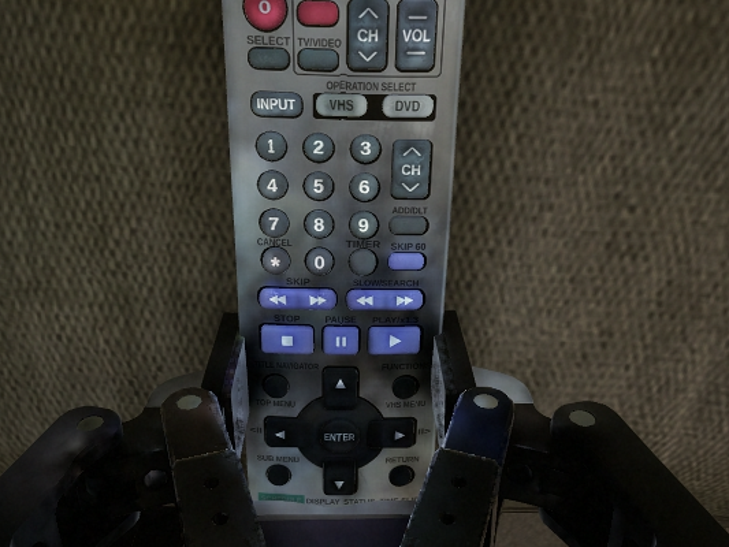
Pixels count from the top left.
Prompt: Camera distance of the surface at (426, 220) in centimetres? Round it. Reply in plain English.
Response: From where the picture was taken, the surface at (426, 220) is about 17 cm away.

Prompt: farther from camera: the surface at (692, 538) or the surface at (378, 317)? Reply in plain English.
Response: Between the surface at (378, 317) and the surface at (692, 538), the one that lies farther from the camera is the surface at (378, 317).

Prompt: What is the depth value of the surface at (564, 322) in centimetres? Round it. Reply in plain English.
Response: The estimated depth of the surface at (564, 322) from the camera is 22 cm.

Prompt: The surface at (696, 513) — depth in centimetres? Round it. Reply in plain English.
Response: From where the picture was taken, the surface at (696, 513) is about 13 cm away.

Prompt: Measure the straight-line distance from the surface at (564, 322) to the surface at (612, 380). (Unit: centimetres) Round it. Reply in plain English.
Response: The distance of the surface at (564, 322) from the surface at (612, 380) is about 3 cm.

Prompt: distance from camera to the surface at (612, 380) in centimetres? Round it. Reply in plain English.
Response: The range from the camera to the surface at (612, 380) is 23 cm.

